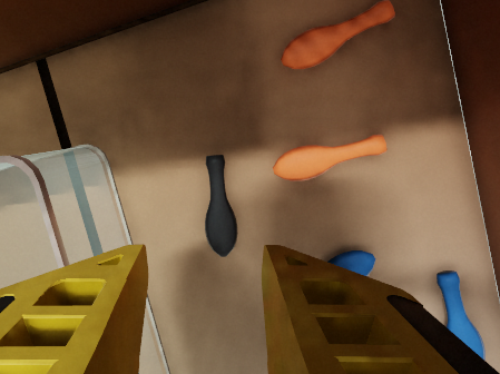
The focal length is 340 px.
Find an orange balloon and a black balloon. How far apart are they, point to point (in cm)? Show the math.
Orange balloon: pixel (309, 45), depth ≈ 14.2 cm
Black balloon: pixel (215, 222), depth ≈ 15.5 cm
Gap in the image plane ≈ 8.7 cm
Depth gap = 15.5 - 14.2 = 1.3 cm
Straight-line distance = √(gap in the image plane² + depth gap²) = √(8.7² + 1.3²) = 8.8 cm
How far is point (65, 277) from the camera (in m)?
0.07
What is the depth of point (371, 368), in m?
0.05
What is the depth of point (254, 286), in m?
0.16
